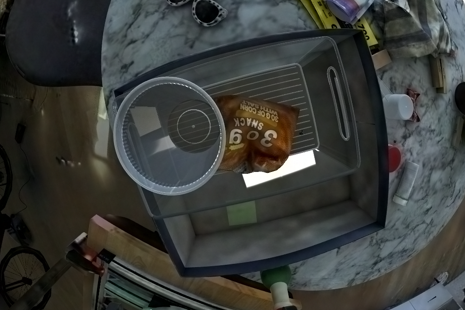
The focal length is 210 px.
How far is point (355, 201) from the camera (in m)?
0.308
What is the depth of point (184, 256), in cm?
30.4
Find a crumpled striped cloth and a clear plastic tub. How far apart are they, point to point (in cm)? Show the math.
Crumpled striped cloth: pixel (403, 26), depth: about 19.6 cm
Clear plastic tub: pixel (145, 126), depth: about 26.2 cm
Offset in the image plane: about 43.8 cm
Depth offset = 26.2 - 19.6 = 6.6 cm
Distance = sqrt(offset in the image plane^2 + depth offset^2) = sqrt(43.8^2 + 6.6^2) = 44.3 cm
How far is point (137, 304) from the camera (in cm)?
45.1
